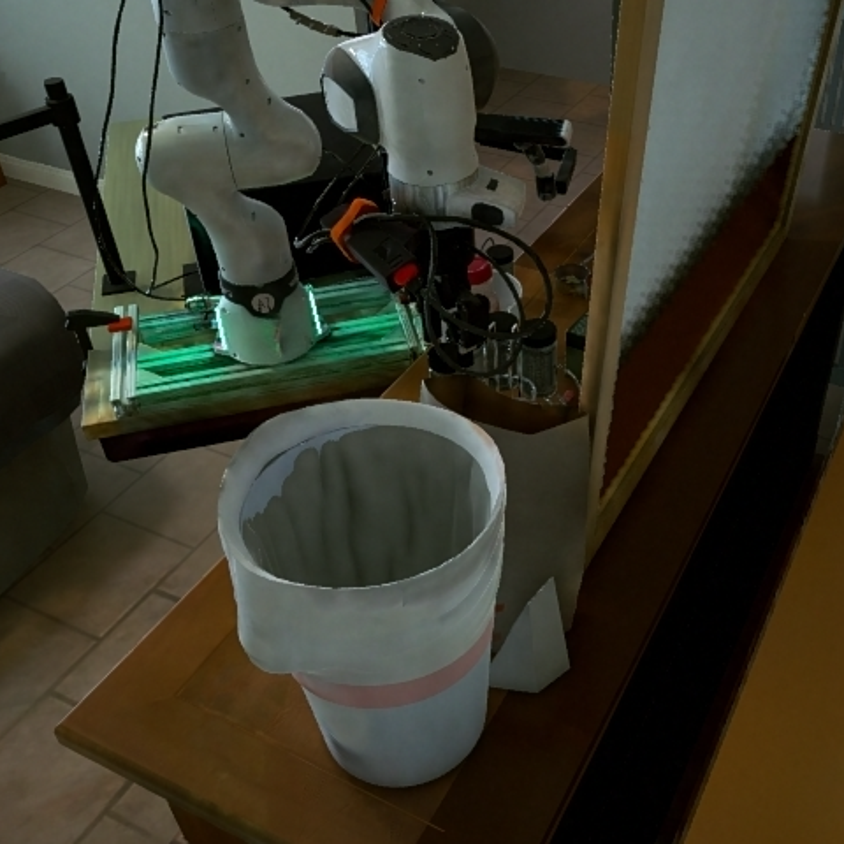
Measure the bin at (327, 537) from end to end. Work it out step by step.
Real size: about 35.6 cm
Opposite edges: (347, 771), (367, 399)
Size in pixels = sqrt((367 - 347)^2 + (771 - 399)^2) = 373 px
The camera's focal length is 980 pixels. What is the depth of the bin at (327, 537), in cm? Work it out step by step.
Depth = focal length * real size / size in pixels = 980 * 35.6 / 373 = 93.5 cm
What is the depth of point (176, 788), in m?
0.953
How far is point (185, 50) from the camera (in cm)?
127.0
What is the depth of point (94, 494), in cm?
254.8
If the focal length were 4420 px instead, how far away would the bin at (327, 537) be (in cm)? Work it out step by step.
Depth = focal length * real size / size in pixels = 4420 * 35.6 / 373 = 421.9 cm
